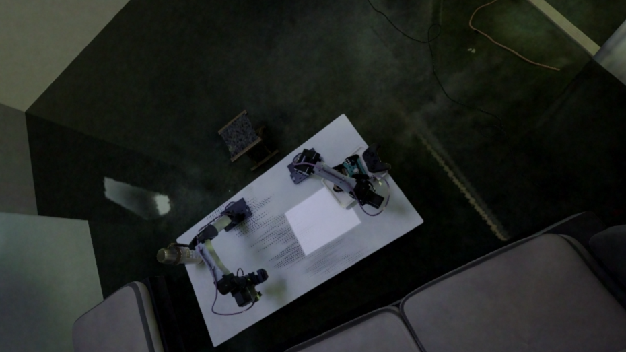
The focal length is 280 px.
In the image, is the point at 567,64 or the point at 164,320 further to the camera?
the point at 164,320

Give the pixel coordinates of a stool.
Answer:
(237, 128)

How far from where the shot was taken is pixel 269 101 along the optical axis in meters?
2.367

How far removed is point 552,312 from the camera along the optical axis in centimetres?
110.1

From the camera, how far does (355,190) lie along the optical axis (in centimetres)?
111.2

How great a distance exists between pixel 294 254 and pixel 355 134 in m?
0.712

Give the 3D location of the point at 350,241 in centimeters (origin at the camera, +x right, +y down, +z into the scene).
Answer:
(17.5, 33.0, 137.6)

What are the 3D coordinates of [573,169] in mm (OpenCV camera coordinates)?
(1349, -22, 1564)

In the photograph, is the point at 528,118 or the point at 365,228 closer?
the point at 365,228

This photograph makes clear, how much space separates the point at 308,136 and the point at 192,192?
1.144 meters

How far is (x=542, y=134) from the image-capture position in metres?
1.654

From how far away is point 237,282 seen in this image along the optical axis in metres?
1.136

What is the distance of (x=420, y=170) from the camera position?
1.819 m

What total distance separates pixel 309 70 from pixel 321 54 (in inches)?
6.07

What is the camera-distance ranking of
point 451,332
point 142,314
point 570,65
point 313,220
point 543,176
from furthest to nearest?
point 142,314 → point 570,65 → point 543,176 → point 313,220 → point 451,332

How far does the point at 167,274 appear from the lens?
90.07 inches

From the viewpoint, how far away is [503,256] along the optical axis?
4.014 ft

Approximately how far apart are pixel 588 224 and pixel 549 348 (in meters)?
0.561
